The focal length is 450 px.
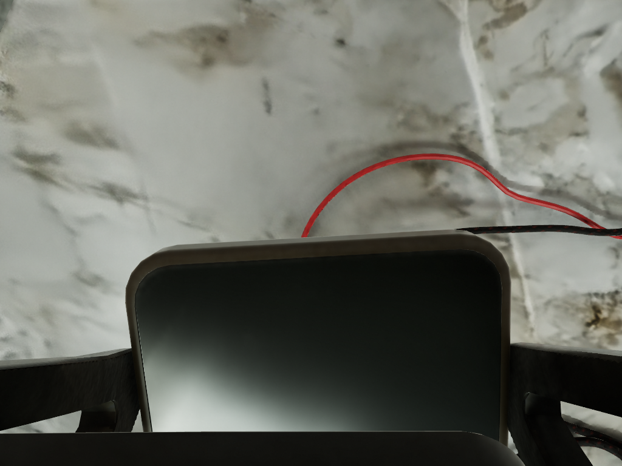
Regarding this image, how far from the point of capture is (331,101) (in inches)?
8.52

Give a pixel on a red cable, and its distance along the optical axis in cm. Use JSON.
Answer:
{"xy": [587, 221], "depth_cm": 21.0}

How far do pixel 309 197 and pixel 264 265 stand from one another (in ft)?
0.46

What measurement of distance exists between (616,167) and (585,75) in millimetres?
47

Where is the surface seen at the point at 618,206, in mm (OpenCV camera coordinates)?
(150, -13, 221)

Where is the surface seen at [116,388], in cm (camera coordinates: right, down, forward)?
(-3.8, 3.0, 8.7)

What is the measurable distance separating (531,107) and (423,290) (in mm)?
165

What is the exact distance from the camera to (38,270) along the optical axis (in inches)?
9.47

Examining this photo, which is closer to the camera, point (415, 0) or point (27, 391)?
point (27, 391)

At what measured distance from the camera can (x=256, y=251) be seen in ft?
0.29

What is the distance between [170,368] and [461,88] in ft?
0.60

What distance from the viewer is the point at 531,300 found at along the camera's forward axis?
23.2 centimetres

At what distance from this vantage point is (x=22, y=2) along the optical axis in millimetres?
213

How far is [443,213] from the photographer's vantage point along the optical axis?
0.738ft

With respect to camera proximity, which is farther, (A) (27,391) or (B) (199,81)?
(B) (199,81)

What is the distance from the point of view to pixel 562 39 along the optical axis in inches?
8.13

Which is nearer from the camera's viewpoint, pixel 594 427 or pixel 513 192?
pixel 513 192

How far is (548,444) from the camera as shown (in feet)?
0.27
